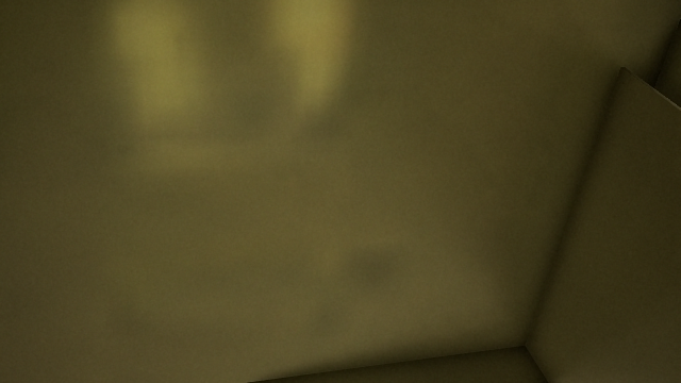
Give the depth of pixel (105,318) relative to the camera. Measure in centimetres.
29 cm
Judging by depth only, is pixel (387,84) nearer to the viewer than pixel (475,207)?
Yes
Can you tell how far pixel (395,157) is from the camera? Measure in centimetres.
28 cm
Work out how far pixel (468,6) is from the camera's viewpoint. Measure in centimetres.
25 cm
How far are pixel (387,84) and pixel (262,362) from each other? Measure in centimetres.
15 cm
